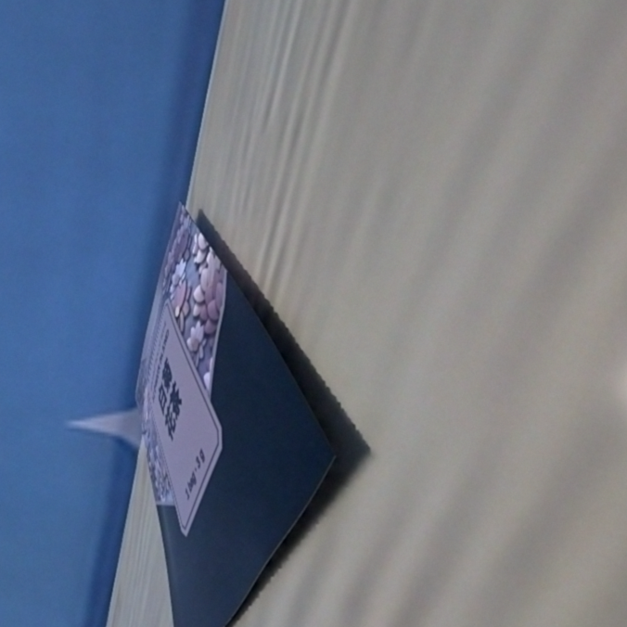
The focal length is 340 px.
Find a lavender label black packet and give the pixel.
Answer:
(237, 428)

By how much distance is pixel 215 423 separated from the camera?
0.058 meters

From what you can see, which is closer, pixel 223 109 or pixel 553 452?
pixel 553 452

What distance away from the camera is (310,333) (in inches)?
1.89

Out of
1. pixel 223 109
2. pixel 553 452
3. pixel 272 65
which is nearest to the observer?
pixel 553 452

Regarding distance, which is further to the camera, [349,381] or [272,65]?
[272,65]

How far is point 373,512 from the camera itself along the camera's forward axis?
3.4cm

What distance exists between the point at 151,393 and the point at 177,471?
0.101ft

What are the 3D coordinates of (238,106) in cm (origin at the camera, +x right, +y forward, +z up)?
(-1.9, 8.4, 4.8)

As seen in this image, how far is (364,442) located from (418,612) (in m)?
0.015

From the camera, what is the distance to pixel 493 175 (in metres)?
0.032

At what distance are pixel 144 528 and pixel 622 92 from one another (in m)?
0.148

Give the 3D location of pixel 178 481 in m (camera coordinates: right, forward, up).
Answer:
(-0.033, 0.072, -0.041)

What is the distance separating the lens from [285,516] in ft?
0.127

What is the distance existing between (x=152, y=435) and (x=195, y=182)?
81 mm

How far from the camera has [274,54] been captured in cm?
7.1

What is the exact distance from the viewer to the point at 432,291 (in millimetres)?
34

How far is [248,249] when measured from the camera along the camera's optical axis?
68 mm
